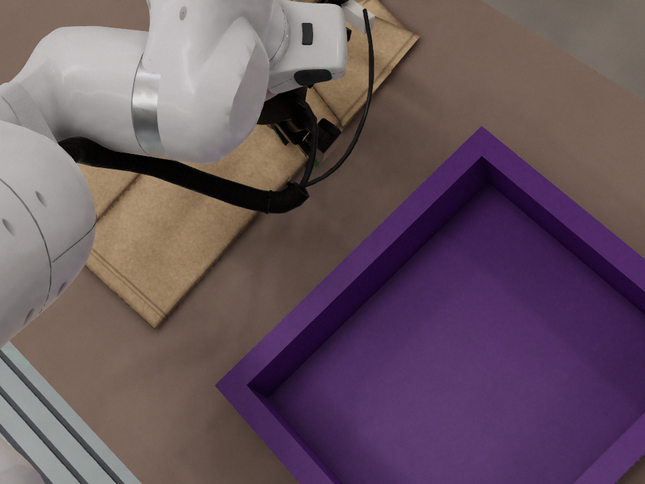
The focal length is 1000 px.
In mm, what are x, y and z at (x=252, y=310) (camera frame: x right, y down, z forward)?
(-71, 69, 1008)

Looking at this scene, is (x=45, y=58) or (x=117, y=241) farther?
(x=117, y=241)

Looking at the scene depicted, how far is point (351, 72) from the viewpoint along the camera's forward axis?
41.77 inches

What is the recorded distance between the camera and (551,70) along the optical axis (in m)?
1.01

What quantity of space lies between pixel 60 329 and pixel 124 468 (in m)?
0.19

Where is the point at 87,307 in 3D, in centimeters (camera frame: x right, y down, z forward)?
(-25.1, 7.0, 105.6)

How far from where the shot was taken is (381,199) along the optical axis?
1013 millimetres

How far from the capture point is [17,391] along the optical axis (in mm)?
1198

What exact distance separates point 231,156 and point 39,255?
0.56 m

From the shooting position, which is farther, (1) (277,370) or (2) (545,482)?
(1) (277,370)

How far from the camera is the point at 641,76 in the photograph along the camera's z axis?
1.91 meters

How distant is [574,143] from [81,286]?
0.53 metres

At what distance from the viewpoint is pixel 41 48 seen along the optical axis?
0.75m

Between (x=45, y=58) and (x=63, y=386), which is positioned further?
(x=63, y=386)

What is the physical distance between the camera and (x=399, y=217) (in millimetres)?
928

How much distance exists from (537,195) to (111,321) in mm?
456

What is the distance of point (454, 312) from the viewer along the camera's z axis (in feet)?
3.12

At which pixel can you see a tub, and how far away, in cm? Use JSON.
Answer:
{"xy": [471, 350], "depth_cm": 93.4}
